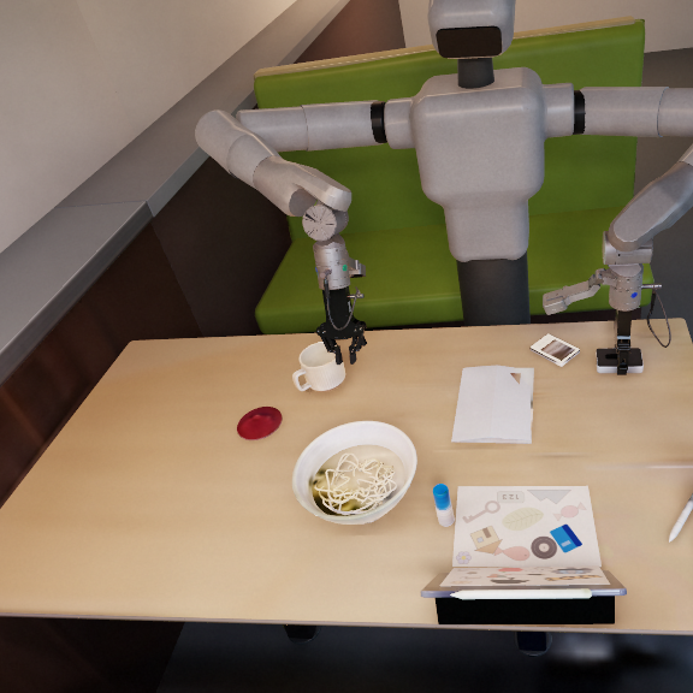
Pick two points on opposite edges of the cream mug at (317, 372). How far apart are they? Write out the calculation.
Physical span ≈ 10.2 cm
Opposite edges: (299, 354), (334, 389)
Span in the image = √((334 - 299)² + (389 - 354)²) = 49 px
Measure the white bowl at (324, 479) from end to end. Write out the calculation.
Physical span ≈ 20.5 cm
Opposite edges: (292, 472), (415, 472)
Span in the image = 415 - 292 = 123 px
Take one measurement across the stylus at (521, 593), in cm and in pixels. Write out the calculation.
Physical span ≈ 17.1 cm
Opposite edges: (449, 595), (591, 593)
Span in the image = √((591 - 449)² + (595 - 593)²) = 142 px
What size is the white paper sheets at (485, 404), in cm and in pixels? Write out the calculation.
Physical span ≈ 14.8 cm
Opposite edges: (457, 403), (532, 406)
Span in the image = √((532 - 457)² + (406 - 403)²) = 75 px
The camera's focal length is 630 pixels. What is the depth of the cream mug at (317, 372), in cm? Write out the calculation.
Distance from the camera = focal length · physical span / span in the image = 630 · 10.2 / 49 = 131.1 cm
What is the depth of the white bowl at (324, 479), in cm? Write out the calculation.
Distance from the camera = focal length · physical span / span in the image = 630 · 20.5 / 123 = 105.0 cm
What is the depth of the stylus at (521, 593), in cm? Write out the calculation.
Distance from the camera = focal length · physical span / span in the image = 630 · 17.1 / 142 = 75.9 cm
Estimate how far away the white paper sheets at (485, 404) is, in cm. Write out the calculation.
Distance from the camera = focal length · physical span / span in the image = 630 · 14.8 / 75 = 124.3 cm
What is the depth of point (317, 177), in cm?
107.6
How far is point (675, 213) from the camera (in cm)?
105.6
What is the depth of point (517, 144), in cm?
123.6
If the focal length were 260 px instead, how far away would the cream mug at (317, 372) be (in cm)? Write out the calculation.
Distance from the camera = focal length · physical span / span in the image = 260 · 10.2 / 49 = 54.1 cm
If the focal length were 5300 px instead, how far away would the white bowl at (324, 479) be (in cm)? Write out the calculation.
Distance from the camera = focal length · physical span / span in the image = 5300 · 20.5 / 123 = 883.3 cm
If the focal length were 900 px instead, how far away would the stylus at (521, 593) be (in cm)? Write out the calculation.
Distance from the camera = focal length · physical span / span in the image = 900 · 17.1 / 142 = 108.4 cm
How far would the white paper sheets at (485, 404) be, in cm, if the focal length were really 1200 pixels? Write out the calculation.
Distance from the camera = focal length · physical span / span in the image = 1200 · 14.8 / 75 = 236.8 cm
